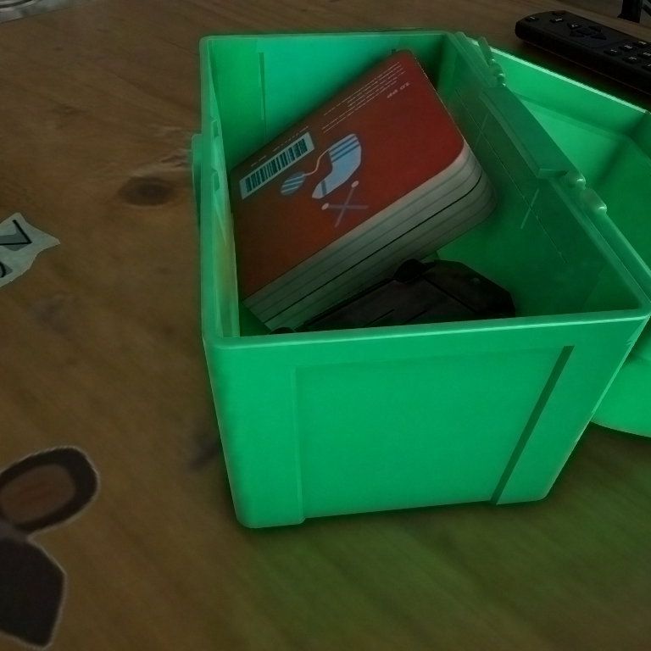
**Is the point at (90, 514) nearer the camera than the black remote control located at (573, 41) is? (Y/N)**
Y

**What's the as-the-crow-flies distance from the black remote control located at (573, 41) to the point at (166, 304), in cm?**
26.7

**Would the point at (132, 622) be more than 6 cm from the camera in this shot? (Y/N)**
Y

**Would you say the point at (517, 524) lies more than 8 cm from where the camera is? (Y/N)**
Y

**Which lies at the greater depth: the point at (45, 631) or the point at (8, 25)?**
point at (8, 25)

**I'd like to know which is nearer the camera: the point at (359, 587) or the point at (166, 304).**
point at (359, 587)

